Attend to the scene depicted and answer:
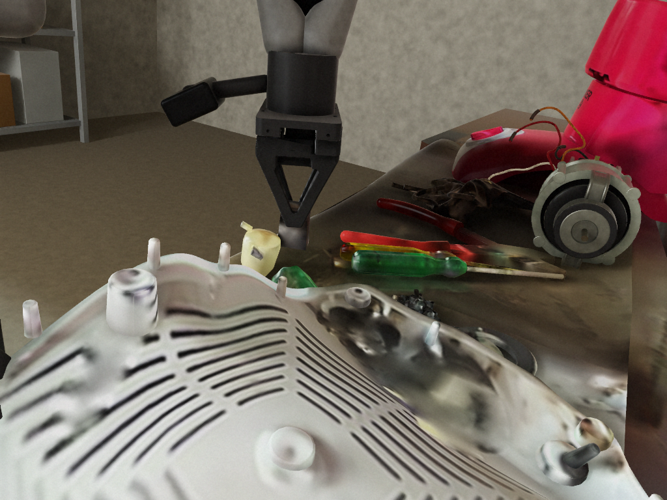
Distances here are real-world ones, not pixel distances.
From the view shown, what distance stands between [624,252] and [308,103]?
40.3 centimetres

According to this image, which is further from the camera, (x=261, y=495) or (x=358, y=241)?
(x=358, y=241)

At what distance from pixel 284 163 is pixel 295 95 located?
0.184ft

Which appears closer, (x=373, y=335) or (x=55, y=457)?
(x=55, y=457)

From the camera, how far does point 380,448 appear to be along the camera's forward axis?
19.4 cm

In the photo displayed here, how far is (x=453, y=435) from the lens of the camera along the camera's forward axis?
24.2cm

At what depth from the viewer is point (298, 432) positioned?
0.179 m

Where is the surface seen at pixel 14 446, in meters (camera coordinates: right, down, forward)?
(-0.102, 0.063, 0.168)

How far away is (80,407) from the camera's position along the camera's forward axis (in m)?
0.181

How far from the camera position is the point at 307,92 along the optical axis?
40.2 cm

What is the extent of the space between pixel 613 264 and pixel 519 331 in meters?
0.210

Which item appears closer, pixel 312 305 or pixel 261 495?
pixel 261 495

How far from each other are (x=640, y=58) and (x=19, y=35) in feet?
2.299

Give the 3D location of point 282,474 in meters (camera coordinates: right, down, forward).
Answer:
(-0.016, 0.072, 0.167)

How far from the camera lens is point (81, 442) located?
17.3cm

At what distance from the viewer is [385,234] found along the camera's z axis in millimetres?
565

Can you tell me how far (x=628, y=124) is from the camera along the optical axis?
0.695 metres

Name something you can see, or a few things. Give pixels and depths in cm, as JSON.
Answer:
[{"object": "brown cloth rag", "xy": [458, 194], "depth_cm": 60.7}, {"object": "green handled screwdriver", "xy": [379, 264], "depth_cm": 45.6}, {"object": "cream rounded knob", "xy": [260, 242], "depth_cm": 41.6}, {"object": "electric motor", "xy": [564, 212], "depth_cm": 50.6}]
